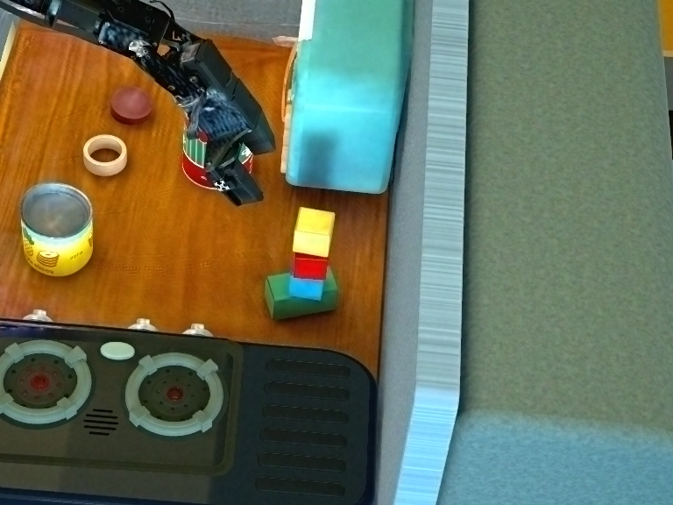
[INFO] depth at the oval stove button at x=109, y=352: 4.6 feet.
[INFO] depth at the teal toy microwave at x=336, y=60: 4.9 feet.
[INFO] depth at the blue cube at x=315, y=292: 4.8 feet.
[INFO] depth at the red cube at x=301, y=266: 4.7 feet.
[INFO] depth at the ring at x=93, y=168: 5.2 feet.
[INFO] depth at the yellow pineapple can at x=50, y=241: 4.8 feet.
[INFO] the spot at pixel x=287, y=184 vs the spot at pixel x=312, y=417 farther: The spot at pixel x=287, y=184.
